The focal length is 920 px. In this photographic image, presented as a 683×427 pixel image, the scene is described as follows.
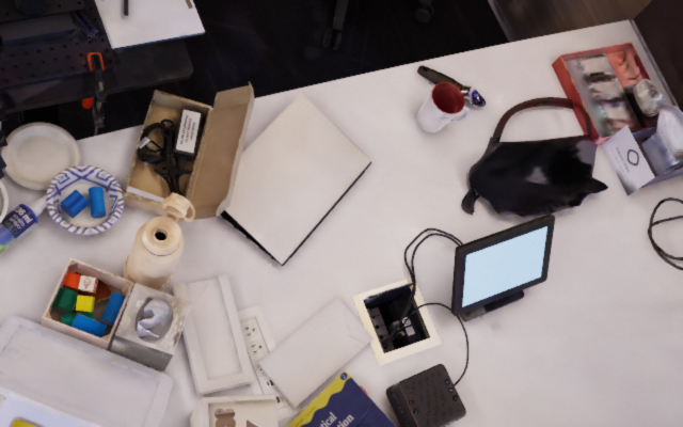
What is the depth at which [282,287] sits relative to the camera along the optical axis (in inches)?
76.65

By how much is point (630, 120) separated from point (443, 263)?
702 millimetres

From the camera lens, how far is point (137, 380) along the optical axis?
5.739ft

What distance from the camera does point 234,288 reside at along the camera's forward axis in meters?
1.914

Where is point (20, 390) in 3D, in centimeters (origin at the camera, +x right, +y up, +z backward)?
(-55.2, -30.4, -158.9)

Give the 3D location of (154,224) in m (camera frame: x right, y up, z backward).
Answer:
(-0.337, -0.020, -1.662)

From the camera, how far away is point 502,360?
2.040 m

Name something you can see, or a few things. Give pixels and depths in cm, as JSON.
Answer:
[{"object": "black shoulder bag", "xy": [514, 172], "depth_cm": 220.2}, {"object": "white rectangular panel", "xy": [300, 351], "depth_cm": 189.0}, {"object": "container", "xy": [144, 329], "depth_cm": 167.8}]

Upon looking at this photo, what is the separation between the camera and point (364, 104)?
2.190 metres

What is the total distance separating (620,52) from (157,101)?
127.4 cm

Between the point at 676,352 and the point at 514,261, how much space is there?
51.4 cm

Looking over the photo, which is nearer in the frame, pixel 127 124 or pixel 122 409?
pixel 122 409

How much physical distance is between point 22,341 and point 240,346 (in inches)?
16.20

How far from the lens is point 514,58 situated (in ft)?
7.835

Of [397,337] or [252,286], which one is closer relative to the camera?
[252,286]

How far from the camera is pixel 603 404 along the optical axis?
2.075 m

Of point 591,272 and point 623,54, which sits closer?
point 591,272

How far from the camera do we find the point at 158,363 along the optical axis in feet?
5.780
